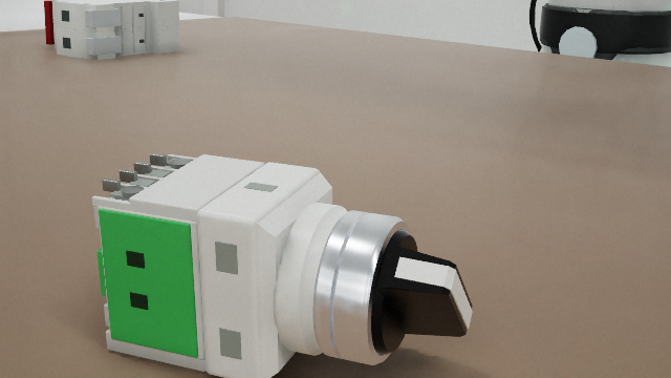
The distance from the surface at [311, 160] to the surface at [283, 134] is 2 in.
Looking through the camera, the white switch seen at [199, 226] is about 7 in away.
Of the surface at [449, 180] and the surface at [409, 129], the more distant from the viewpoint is the surface at [409, 129].
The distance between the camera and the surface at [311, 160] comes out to 14 in.
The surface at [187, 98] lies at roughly 19 in from the camera.
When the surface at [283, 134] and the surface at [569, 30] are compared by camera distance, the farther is the surface at [569, 30].
